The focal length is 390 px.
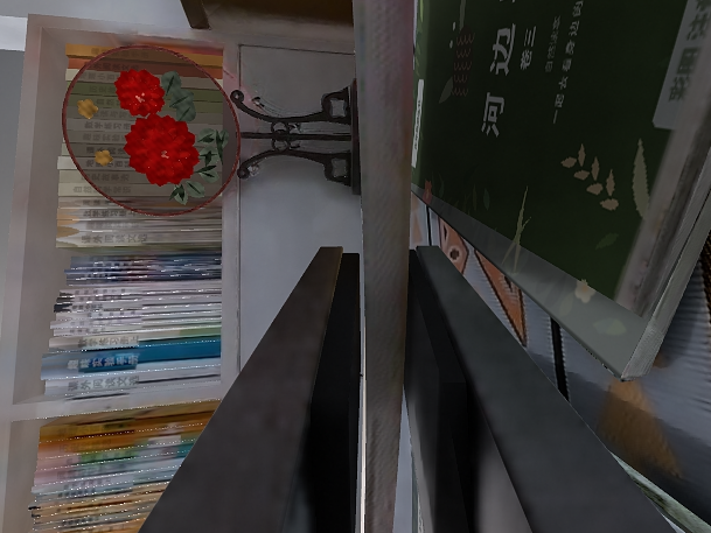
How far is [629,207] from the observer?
0.097 meters

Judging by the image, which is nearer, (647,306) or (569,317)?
(647,306)

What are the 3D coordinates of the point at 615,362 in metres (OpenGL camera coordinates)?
(0.071, -0.026, -0.102)

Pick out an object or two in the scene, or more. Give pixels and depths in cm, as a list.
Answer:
- embroidered round fan [166, 106]: 50.2 cm

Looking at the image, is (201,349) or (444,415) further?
(201,349)

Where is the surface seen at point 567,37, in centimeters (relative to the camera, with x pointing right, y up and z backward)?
(6.8, 7.3, -11.4)

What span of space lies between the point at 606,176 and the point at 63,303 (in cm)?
64.5

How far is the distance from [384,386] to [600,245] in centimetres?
8.4

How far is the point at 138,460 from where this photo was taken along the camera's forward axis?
536mm

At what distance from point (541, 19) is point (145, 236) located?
57.6 cm

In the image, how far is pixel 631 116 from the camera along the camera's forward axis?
0.094 m

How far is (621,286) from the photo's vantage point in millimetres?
101

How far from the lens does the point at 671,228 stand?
0.086 meters

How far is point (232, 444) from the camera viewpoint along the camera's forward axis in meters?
0.027

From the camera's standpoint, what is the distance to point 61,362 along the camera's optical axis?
53.7 cm

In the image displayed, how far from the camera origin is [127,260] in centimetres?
58.5

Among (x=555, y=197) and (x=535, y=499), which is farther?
(x=555, y=197)

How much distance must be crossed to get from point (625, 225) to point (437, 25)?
7.18 inches
